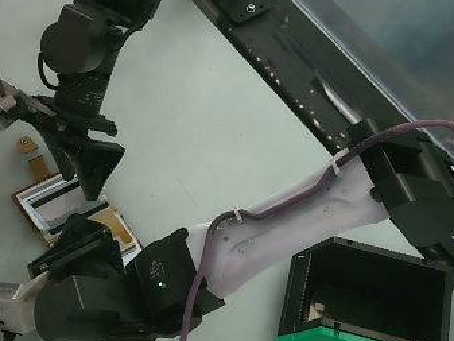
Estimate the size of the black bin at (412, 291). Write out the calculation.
Actual size ≈ 18.6 cm
Edge pixels: (286, 283), (451, 305)
Apparent size = √((451 − 286)² + (305 − 283)²) = 166 px
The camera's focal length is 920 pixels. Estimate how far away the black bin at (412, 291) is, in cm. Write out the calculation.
Depth = focal length × actual size / apparent size = 920 × 18.6 / 166 = 103.1 cm
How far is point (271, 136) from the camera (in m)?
1.262
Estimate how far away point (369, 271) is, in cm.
110.6
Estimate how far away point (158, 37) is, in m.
1.349
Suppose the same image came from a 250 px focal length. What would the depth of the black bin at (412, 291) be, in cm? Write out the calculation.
Depth = focal length × actual size / apparent size = 250 × 18.6 / 166 = 28.0 cm
